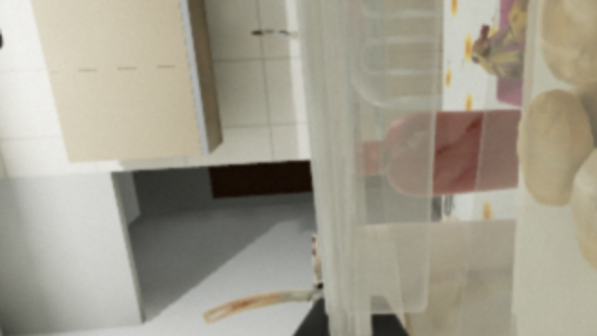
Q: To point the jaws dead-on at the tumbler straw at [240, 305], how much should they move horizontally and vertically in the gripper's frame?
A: left by 87 millimetres and down by 169 millimetres
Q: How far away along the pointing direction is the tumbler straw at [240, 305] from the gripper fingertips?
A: 190 millimetres
